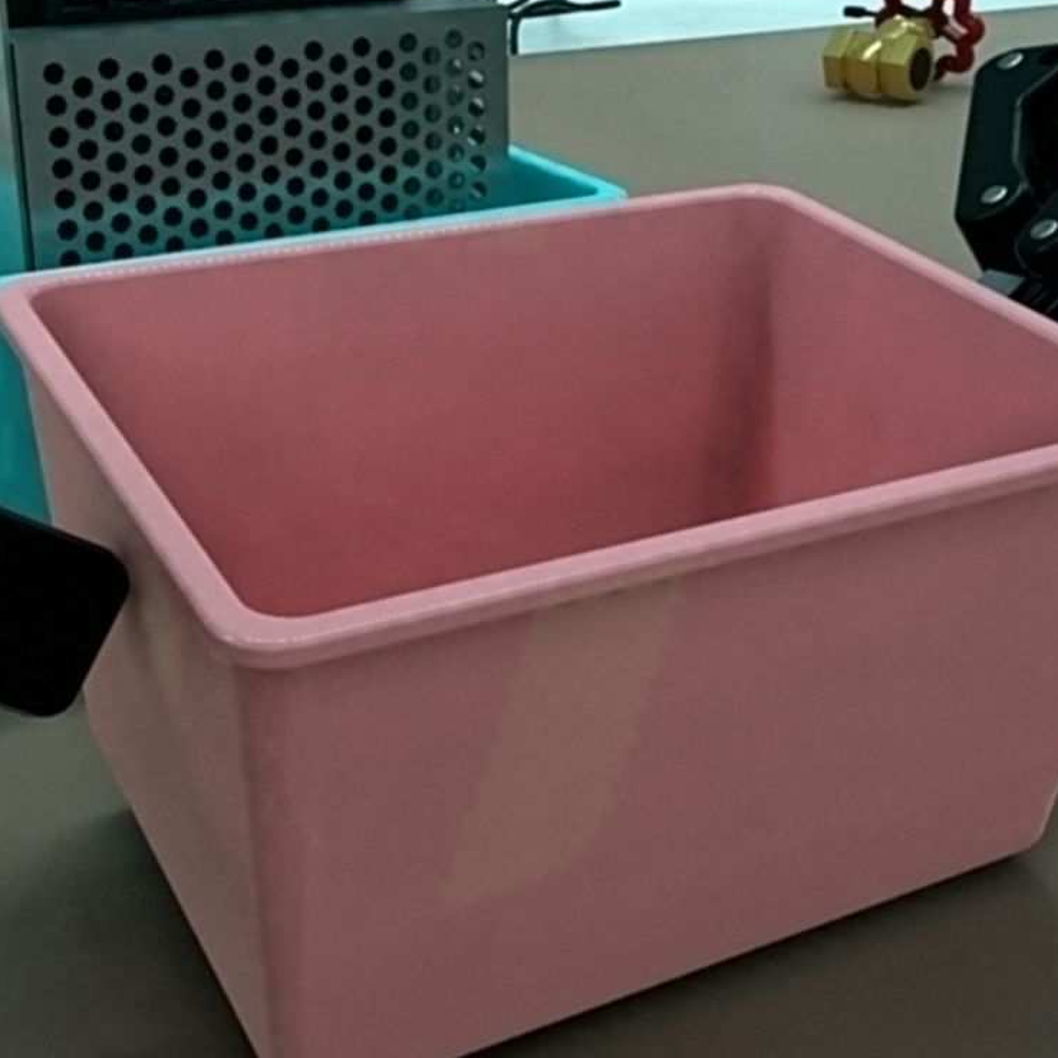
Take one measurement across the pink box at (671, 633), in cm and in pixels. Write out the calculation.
True span ≈ 12.3 cm
Edge pixels: (568, 206), (749, 950)
Apparent span = √((749 - 568)² + (950 - 206)²) = 766 px
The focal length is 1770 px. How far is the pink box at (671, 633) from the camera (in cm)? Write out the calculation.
Distance from the camera = focal length · true span / apparent span = 1770 · 12.3 / 766 = 28.4 cm
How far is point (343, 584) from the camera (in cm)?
29.7
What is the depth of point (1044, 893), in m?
0.264
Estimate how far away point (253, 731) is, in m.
0.185
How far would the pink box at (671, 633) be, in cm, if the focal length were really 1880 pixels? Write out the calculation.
Distance from the camera = focal length · true span / apparent span = 1880 · 12.3 / 766 = 30.2 cm
